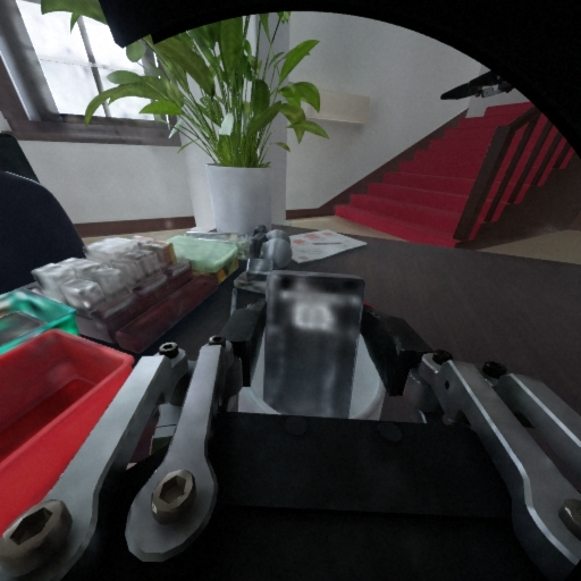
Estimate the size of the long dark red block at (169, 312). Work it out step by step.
Physical size ≈ 14.6 cm
Opposite edges: (122, 347), (216, 279)
Apparent size = sqrt((216 - 122)^2 + (347 - 279)^2) = 116 px
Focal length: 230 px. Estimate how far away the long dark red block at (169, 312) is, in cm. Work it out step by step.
Distance from the camera = focal length * physical size / apparent size = 230 * 14.6 / 116 = 28.9 cm
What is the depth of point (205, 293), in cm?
33.4
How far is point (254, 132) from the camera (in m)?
0.504
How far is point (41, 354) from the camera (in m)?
0.191
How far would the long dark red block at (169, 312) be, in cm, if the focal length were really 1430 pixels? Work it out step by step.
Distance from the camera = focal length * physical size / apparent size = 1430 * 14.6 / 116 = 180.0 cm
